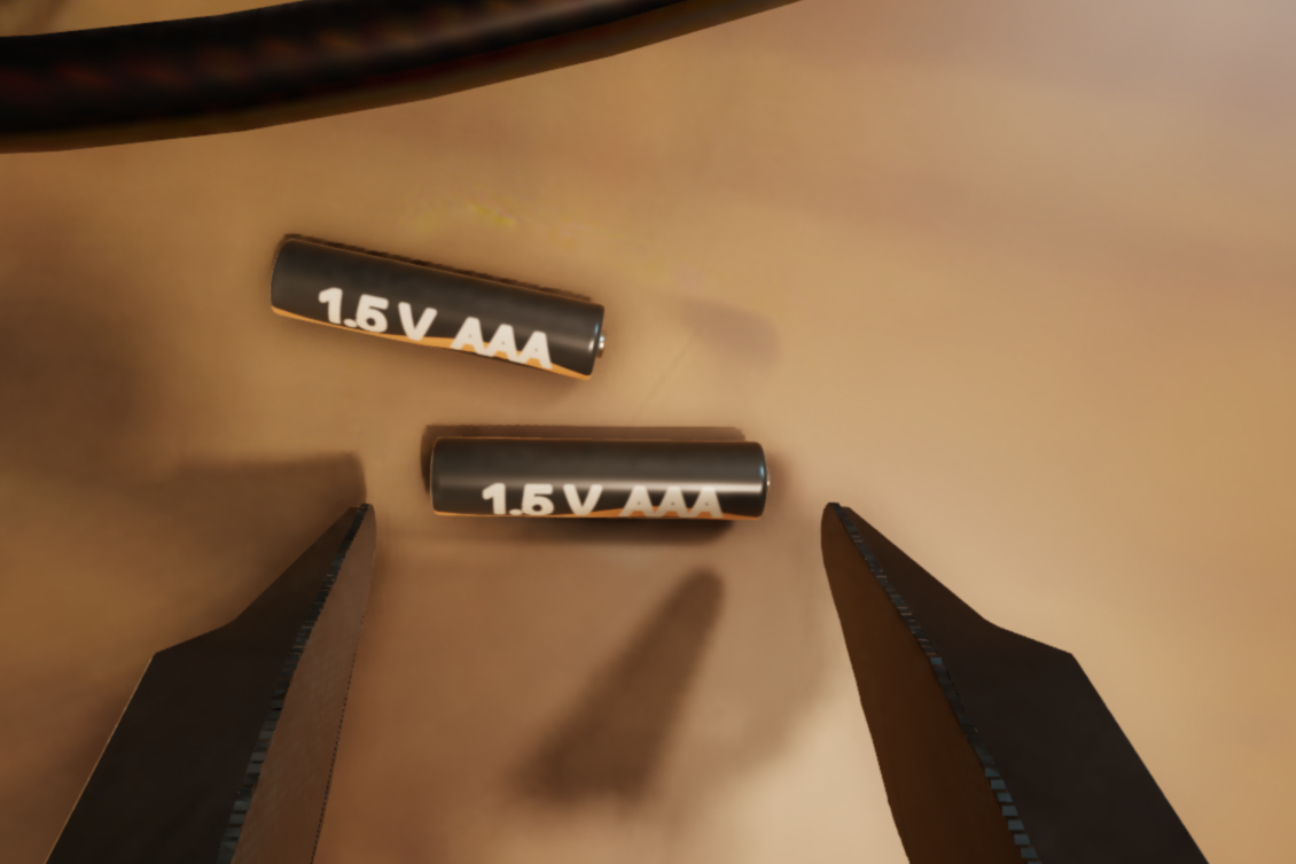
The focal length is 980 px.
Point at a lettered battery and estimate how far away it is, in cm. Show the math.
Pixel: (742, 489)
Opposite edges: (430, 475), (770, 480)
Size in pixels = √((770 - 430)² + (480 - 475)²) = 340 px
Actual size ≈ 4.3 cm
Distance from the camera = focal length · actual size / size in pixels = 980 · 4.3 / 340 = 12.4 cm
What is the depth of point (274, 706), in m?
0.081
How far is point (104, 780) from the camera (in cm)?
7.5
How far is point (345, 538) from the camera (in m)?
0.109
